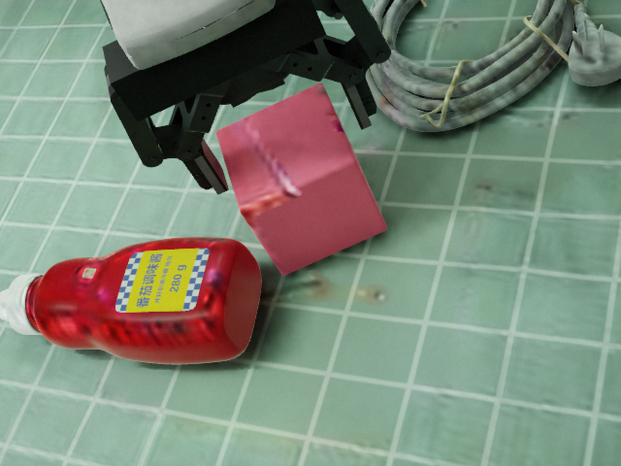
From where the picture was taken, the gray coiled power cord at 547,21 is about 617mm away.
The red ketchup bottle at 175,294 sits 551mm from the camera.
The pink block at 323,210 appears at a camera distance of 558mm.
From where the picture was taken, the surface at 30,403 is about 605mm away.
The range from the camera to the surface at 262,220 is 551mm.
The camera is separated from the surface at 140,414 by 574mm.
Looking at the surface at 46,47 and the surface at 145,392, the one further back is the surface at 46,47.
